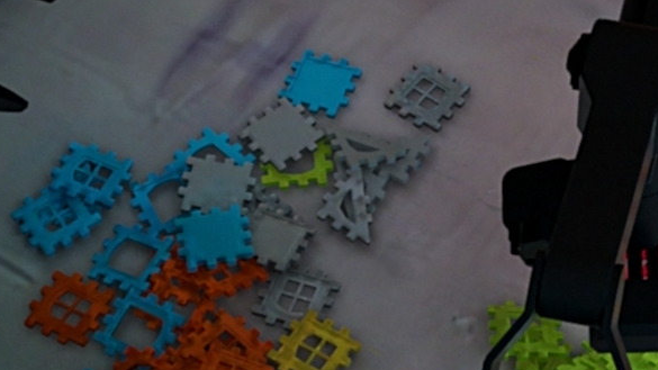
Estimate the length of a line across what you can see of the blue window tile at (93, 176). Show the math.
Physical size ≈ 5.4 cm
Edges: (59, 163), (123, 188)
Size in the image = √((123 - 59)² + (188 - 163)²) = 69 px
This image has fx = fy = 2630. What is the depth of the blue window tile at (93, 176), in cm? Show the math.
Depth = focal length · physical size / size in the image = 2630 · 5.4 / 69 = 205.8 cm
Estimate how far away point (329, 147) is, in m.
2.00
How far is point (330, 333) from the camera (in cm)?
190.6
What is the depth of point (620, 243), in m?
1.46
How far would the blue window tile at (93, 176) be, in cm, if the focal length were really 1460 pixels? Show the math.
Depth = focal length · physical size / size in the image = 1460 · 5.4 / 69 = 114.3 cm
